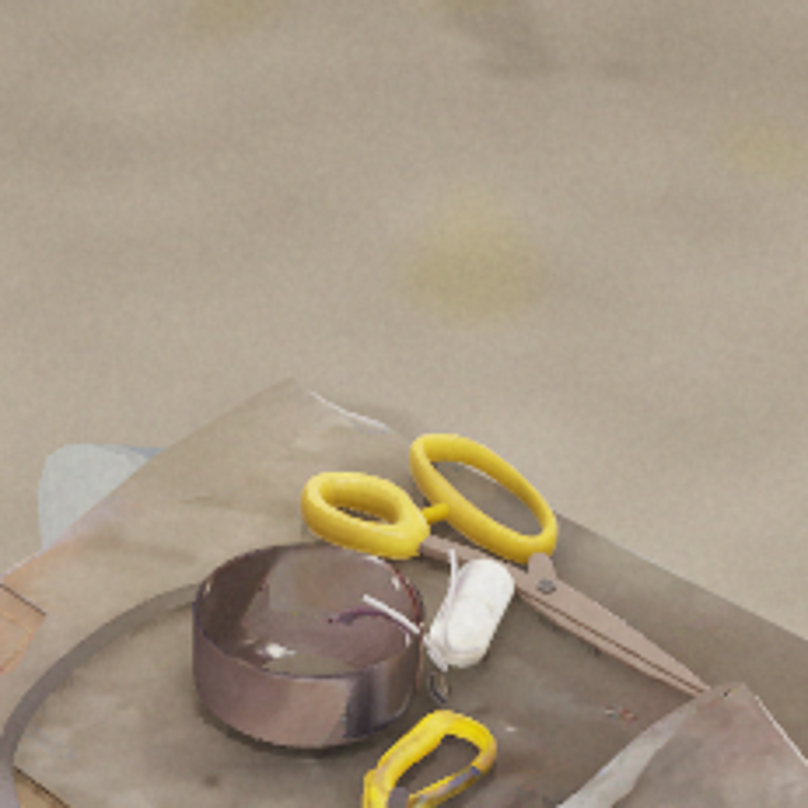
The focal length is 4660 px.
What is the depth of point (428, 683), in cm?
213.5
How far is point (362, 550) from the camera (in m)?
2.228
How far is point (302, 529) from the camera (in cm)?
224.6
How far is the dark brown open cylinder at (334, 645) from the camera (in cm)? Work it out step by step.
Physical size ≈ 10.4 cm
Edges: (193, 645), (423, 645)
Size in pixels = 423 − 193 = 230 px
Distance = focal length × physical size ÷ size in pixels = 4660 × 10.4 ÷ 230 = 210.7 cm
